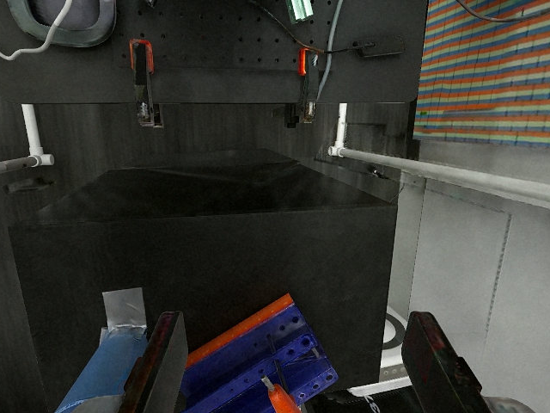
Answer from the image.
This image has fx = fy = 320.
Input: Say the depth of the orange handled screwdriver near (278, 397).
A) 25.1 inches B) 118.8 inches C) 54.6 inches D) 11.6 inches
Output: D
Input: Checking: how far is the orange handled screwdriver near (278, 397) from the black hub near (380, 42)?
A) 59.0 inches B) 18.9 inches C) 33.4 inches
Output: B
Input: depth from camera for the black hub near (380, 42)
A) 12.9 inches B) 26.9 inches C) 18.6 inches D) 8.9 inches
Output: C
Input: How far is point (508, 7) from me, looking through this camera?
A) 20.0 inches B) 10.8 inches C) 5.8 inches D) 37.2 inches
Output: D
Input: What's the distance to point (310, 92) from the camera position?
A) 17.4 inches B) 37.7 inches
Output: A
